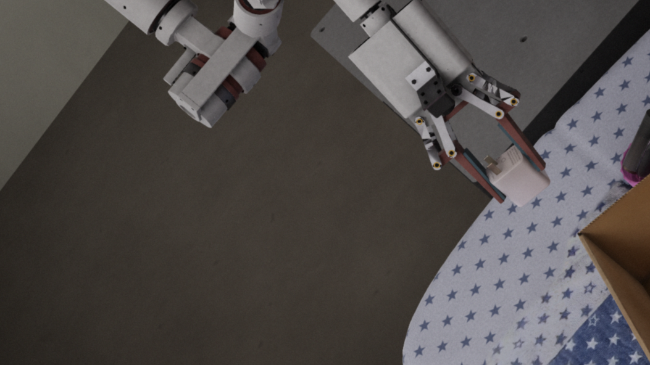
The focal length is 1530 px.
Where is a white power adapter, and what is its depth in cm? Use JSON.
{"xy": [502, 171], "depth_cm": 145.1}
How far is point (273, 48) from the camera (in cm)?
176.4
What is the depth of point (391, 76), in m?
1.44
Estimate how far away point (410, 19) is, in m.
1.42
